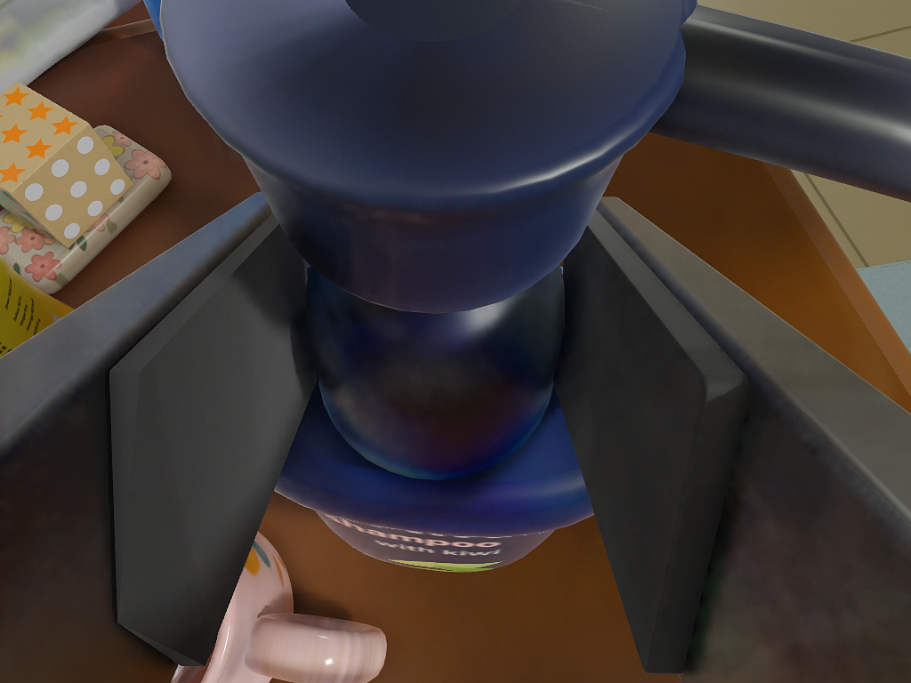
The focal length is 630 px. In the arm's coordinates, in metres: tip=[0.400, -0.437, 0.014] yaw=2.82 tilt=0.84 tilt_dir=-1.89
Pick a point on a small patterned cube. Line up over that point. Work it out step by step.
Small patterned cube: pixel (62, 171)
Where the gripper would land: (438, 334)
Gap right in the picture ≈ -0.205 m
Gap up in the picture ≈ 0.174 m
Picture right, in the arm's axes = (cos(yaw), sin(yaw)) = (cos(2.82), sin(2.82)) = (-0.949, 0.316)
Picture up, in the arm's axes = (-sin(yaw), cos(yaw)) = (-0.316, -0.949)
Move = gap right * picture right + gap up * picture up = -0.205 * (-0.949, 0.316) + 0.174 * (-0.316, -0.949) = (0.140, -0.230) m
Target = tip + move = (0.400, -0.437) + (0.140, -0.230) = (0.540, -0.667) m
Distance to move = sqrt(0.140^2 + (-0.230)^2) = 0.269 m
Lined up before moving (within 0.02 m)? 0.269 >= 0.02, so no
